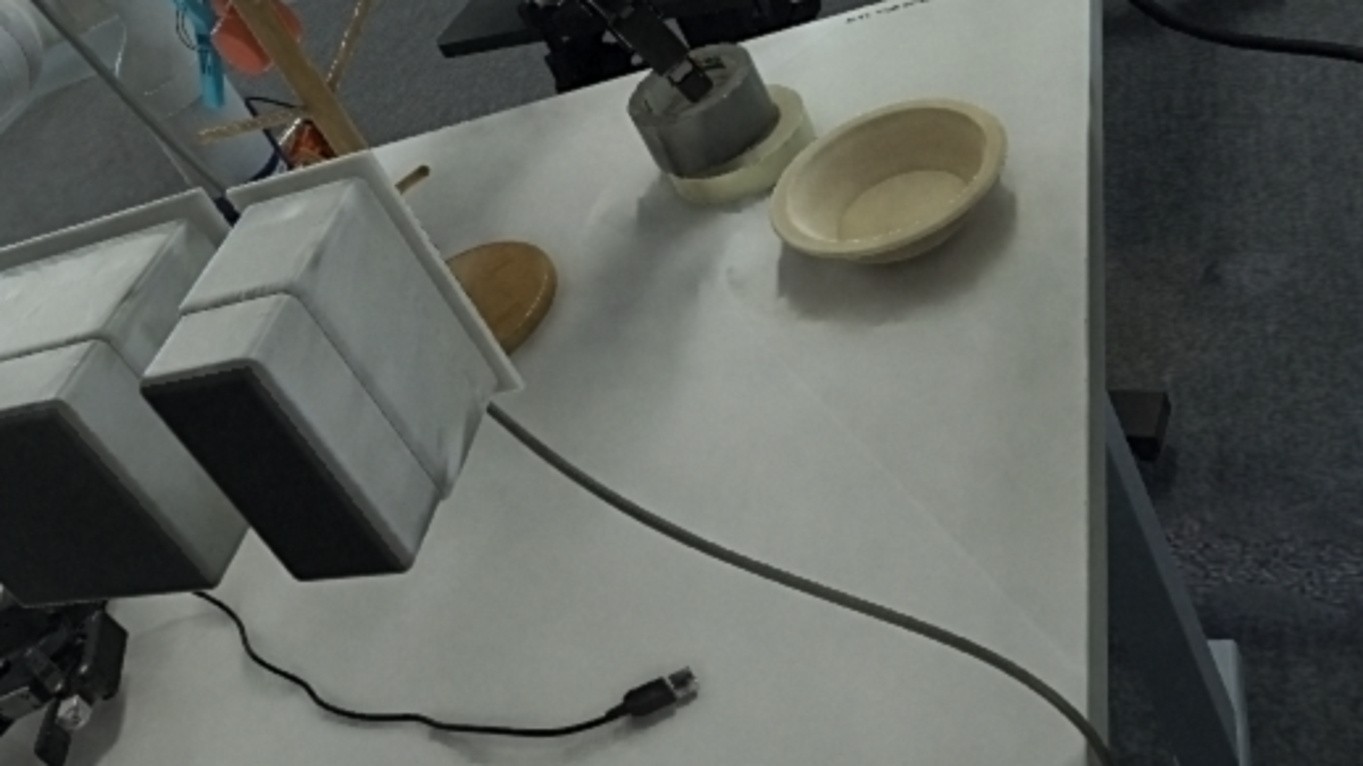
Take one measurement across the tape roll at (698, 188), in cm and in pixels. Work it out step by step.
Actual size: about 11.0 cm
Edge pixels: (696, 202), (805, 102)
Size in pixels = sqrt((805 - 696)^2 + (202 - 102)^2) = 148 px
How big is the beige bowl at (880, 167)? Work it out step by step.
Actual size: about 15.6 cm
Edge pixels: (780, 239), (1004, 127)
Size in pixels = sqrt((1004 - 780)^2 + (239 - 127)^2) = 250 px
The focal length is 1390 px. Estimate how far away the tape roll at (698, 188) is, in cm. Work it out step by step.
Depth = focal length * actual size / size in pixels = 1390 * 11.0 / 148 = 103.3 cm
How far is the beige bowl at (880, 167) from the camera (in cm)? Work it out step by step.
Depth = focal length * actual size / size in pixels = 1390 * 15.6 / 250 = 86.7 cm
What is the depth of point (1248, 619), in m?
1.372
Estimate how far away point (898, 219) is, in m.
0.918
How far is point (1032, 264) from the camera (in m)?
0.823
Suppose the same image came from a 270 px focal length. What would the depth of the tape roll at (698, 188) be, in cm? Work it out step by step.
Depth = focal length * actual size / size in pixels = 270 * 11.0 / 148 = 20.1 cm
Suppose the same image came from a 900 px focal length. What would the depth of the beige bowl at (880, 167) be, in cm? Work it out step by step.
Depth = focal length * actual size / size in pixels = 900 * 15.6 / 250 = 56.2 cm
